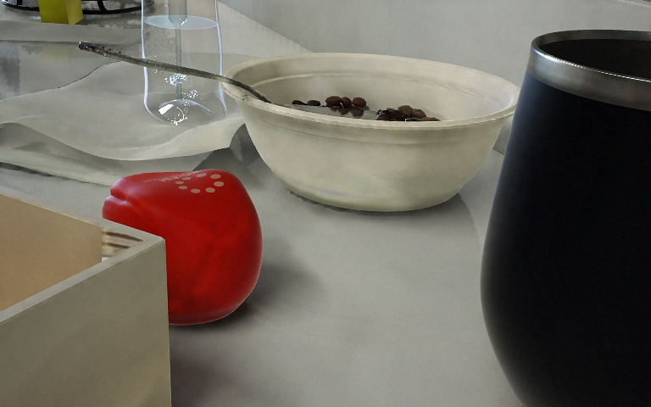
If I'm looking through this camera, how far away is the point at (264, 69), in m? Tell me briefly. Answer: The depth at the point at (264, 69) is 0.463 m.
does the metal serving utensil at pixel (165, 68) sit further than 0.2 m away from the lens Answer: yep
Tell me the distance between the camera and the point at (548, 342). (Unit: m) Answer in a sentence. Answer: The range from the camera to the point at (548, 342) is 0.219 m.
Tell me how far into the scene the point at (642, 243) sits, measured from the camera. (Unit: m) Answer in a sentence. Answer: Measured from the camera, the point at (642, 243) is 0.199 m away.
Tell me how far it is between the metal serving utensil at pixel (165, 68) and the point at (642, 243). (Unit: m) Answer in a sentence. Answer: The metal serving utensil at pixel (165, 68) and the point at (642, 243) sit about 0.208 m from each other.
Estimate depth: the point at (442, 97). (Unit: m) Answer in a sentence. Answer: In this image, the depth of the point at (442, 97) is roughly 0.478 m.
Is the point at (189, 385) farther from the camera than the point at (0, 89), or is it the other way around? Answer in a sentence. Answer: In this photo, of the point at (189, 385) and the point at (0, 89), the more distant one is the point at (0, 89).
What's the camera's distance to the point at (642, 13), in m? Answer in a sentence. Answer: The point at (642, 13) has a depth from the camera of 0.390 m.
